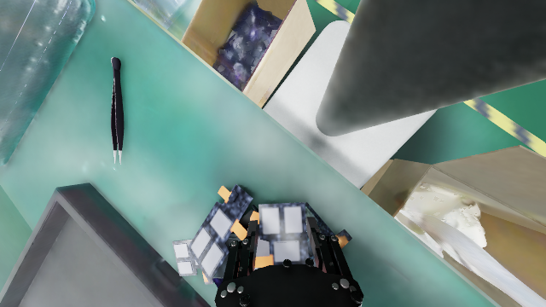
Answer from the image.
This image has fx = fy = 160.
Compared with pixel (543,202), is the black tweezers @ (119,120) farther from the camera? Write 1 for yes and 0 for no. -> 0
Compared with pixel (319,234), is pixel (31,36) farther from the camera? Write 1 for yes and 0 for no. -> 1
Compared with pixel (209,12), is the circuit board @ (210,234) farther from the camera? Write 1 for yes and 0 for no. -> 0
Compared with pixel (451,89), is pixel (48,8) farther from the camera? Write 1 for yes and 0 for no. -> 1
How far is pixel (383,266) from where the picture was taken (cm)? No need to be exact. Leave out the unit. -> 17
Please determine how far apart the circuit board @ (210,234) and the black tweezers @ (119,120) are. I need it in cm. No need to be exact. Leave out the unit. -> 20
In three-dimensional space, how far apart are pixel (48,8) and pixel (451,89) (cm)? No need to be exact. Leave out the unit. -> 42
